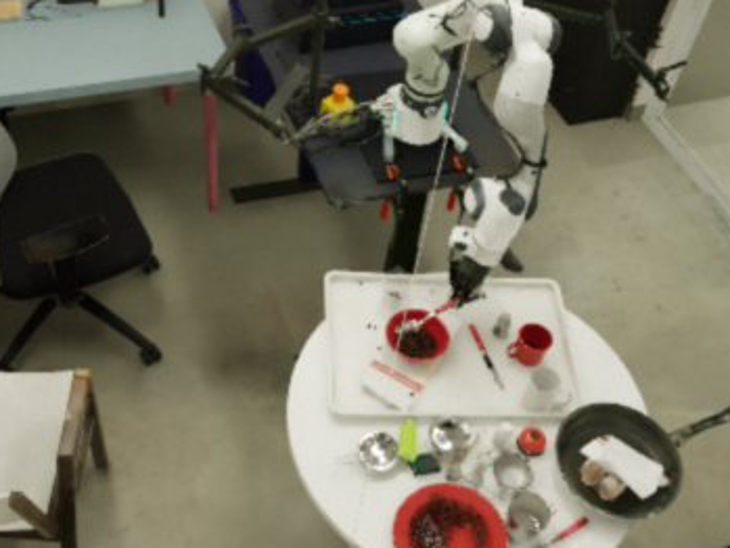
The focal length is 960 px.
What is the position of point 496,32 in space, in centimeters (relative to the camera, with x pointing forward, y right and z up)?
(210.2, 29.1, 53.3)

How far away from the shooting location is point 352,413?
2.28m

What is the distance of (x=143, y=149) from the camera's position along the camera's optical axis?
12.743 feet

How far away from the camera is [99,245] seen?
293.9 cm

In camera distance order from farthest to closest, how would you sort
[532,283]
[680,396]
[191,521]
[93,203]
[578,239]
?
1. [578,239]
2. [680,396]
3. [93,203]
4. [191,521]
5. [532,283]

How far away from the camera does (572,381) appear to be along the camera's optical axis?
2.44 metres

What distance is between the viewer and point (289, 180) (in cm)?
376.9

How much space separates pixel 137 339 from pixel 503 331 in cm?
128.4

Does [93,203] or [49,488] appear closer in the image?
[49,488]

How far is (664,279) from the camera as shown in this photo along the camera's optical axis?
3748 millimetres

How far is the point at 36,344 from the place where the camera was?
126.60 inches

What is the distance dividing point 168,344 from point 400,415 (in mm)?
1238

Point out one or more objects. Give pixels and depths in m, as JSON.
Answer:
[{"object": "black frying pan", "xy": [657, 442], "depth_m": 2.326}, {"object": "grey metal container", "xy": [526, 523], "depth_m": 2.170}, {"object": "white towel", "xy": [628, 465], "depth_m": 2.183}]

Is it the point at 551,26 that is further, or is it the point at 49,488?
the point at 49,488

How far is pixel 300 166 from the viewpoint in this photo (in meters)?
3.71

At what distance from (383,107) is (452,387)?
0.80 metres

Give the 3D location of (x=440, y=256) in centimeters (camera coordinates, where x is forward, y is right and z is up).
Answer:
(368.9, 29.0, 6.8)

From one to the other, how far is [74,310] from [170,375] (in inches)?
16.84
